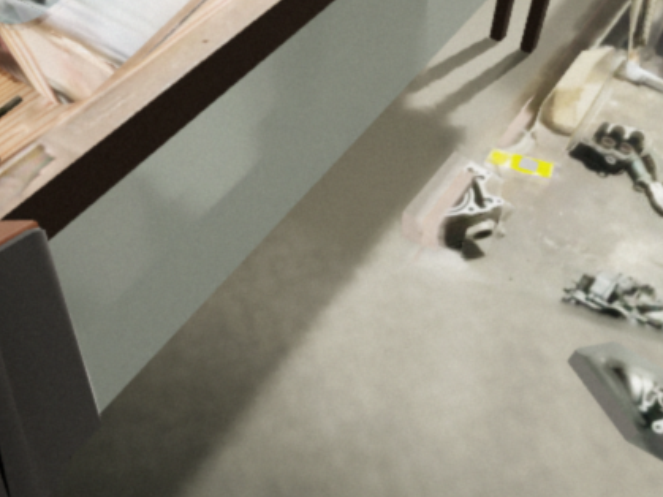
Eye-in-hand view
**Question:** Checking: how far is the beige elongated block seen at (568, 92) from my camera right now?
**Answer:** 106 cm.

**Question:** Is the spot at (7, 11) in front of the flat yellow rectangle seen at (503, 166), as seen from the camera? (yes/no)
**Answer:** Yes

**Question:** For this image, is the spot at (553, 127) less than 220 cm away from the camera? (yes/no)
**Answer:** Yes

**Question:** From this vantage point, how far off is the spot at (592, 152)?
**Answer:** Close to 101 cm.

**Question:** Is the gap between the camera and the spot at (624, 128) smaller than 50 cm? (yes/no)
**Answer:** No

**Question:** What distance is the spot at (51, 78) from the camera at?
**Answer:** About 29 cm.

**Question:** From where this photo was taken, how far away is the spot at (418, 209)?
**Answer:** Somewhere near 89 cm.

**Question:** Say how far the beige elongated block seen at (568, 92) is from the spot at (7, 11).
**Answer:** About 101 cm, straight-line.

